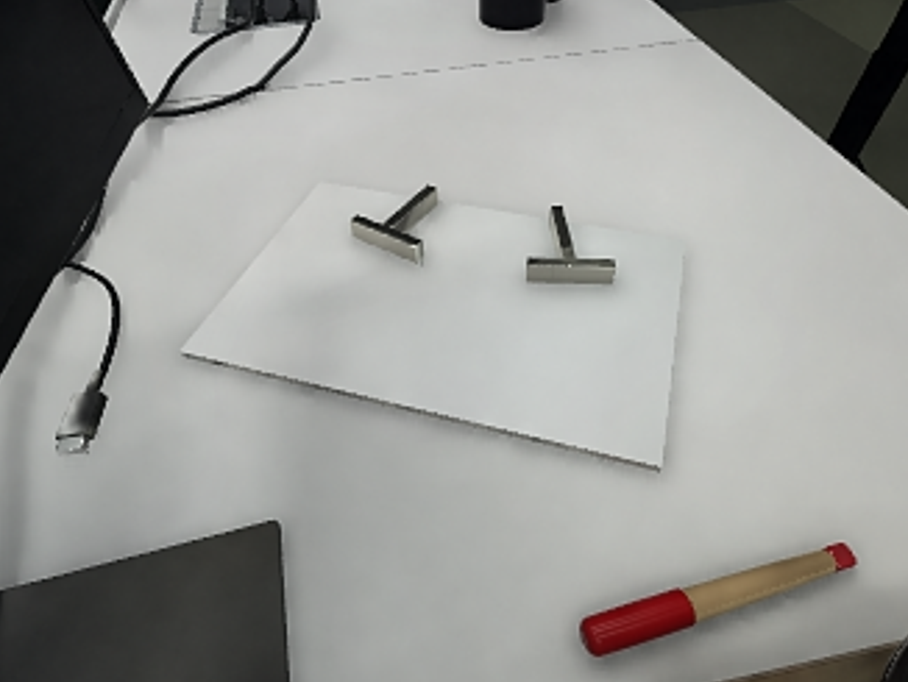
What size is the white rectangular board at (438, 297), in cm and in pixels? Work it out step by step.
Actual span: about 29.3 cm
Edge pixels: (259, 254), (673, 355)
Span in the image = sqrt((673 - 259)^2 + (355 - 254)^2) = 426 px
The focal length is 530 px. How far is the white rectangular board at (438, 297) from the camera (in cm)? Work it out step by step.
Depth = focal length * actual span / span in the image = 530 * 29.3 / 426 = 36.5 cm
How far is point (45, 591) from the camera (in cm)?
24.3
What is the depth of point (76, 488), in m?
0.281
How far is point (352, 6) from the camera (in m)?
0.689
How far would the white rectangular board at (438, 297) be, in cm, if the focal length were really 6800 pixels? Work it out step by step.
Depth = focal length * actual span / span in the image = 6800 * 29.3 / 426 = 467.7 cm
